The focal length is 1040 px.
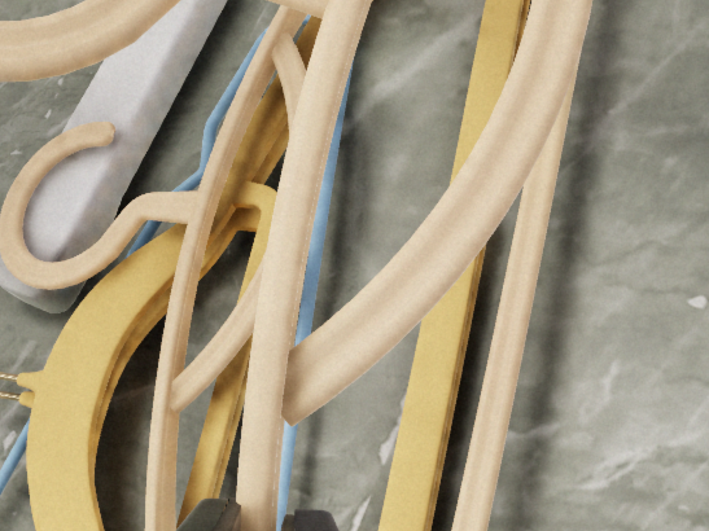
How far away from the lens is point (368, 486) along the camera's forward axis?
30.7 centimetres

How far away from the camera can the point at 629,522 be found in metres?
0.276

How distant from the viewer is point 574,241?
12.45 inches

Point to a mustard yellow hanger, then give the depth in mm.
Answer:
[114, 305], 342 mm

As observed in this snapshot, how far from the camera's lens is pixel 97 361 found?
33.4cm

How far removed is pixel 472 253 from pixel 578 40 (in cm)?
3.8

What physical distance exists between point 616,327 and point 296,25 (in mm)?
151

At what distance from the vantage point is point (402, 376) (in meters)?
0.318

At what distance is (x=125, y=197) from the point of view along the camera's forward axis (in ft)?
1.283

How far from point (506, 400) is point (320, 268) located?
3.52 inches

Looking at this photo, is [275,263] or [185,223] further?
[185,223]

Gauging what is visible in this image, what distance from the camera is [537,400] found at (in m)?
0.299

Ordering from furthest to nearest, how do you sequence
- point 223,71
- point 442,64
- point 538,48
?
1. point 223,71
2. point 442,64
3. point 538,48

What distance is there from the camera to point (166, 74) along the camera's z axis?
38.7cm

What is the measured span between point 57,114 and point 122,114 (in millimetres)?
59

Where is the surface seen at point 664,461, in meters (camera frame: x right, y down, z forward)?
(0.082, 0.052, 0.280)

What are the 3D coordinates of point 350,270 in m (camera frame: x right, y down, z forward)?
(-0.001, 0.001, 0.341)

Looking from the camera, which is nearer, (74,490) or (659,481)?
(659,481)

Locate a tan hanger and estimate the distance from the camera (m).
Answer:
(394,290), 0.149 m
